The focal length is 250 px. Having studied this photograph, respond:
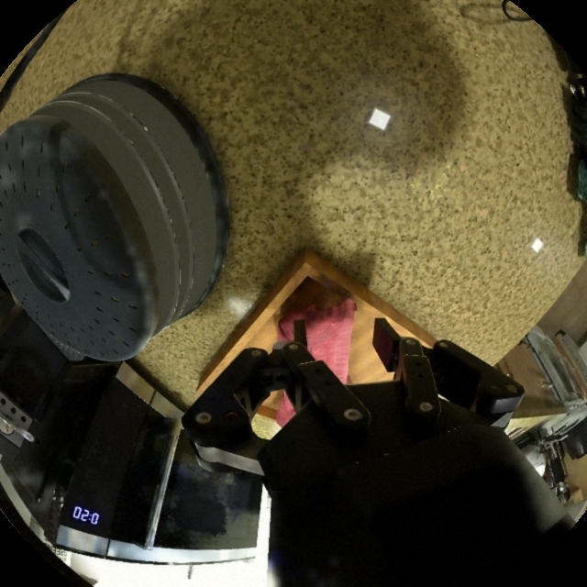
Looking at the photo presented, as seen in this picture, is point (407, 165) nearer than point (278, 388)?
No

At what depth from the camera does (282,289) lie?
7.54 inches

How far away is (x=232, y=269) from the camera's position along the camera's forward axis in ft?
0.696

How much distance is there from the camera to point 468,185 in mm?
151

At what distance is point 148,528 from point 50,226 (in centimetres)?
34.5

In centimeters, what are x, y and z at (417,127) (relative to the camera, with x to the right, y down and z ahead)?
(8.5, -11.3, 13.1)

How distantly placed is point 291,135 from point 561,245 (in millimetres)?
312

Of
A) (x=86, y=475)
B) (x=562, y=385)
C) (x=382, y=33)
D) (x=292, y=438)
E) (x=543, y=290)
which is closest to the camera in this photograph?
(x=292, y=438)

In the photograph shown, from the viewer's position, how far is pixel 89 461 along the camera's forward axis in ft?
0.566

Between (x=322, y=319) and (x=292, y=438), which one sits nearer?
(x=292, y=438)

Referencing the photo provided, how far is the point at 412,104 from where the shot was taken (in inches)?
4.77

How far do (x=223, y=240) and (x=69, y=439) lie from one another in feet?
1.037

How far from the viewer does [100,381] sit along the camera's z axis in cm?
25.6

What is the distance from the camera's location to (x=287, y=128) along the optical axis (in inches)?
5.54

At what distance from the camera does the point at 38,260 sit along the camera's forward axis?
4.53 inches

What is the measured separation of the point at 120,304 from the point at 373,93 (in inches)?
8.30

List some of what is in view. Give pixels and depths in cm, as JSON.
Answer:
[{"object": "gray microwave cover", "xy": [156, 141], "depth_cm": 11.3}, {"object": "wooden tray wall", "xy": [260, 312], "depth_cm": 21.5}]

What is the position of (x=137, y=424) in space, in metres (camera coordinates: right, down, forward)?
(-0.214, 0.179, 0.265)
